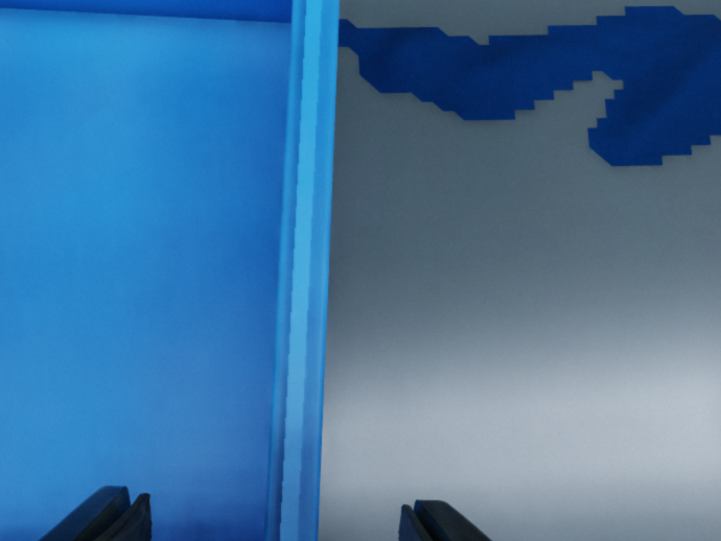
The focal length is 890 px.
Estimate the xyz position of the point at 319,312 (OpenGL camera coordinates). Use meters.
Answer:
(-0.006, -0.007, -0.138)

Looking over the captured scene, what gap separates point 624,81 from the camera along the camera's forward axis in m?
0.27

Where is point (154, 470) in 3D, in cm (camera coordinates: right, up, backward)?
(-5.4, -5.2, -22.8)

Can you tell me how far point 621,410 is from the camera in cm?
24.2

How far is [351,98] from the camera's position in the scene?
0.26m

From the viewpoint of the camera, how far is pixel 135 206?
0.807ft

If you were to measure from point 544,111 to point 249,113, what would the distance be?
0.09 meters

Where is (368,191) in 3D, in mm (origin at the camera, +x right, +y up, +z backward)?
(2, 22, -255)

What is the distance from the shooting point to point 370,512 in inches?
9.11

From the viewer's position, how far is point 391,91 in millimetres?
262

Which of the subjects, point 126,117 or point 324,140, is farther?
point 126,117

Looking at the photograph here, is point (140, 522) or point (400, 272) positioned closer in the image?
point (140, 522)

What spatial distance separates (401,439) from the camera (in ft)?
0.78

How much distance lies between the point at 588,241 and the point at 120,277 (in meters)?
0.13

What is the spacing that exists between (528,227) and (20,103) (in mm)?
148

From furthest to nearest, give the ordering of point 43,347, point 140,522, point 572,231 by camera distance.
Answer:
point 572,231, point 43,347, point 140,522

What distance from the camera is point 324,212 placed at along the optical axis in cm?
14.2

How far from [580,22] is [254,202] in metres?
0.11

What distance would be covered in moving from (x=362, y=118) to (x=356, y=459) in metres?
0.10

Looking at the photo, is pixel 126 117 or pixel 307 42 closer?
pixel 307 42

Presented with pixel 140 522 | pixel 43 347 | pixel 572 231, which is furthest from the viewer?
pixel 572 231

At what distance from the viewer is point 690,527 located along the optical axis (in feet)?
0.77
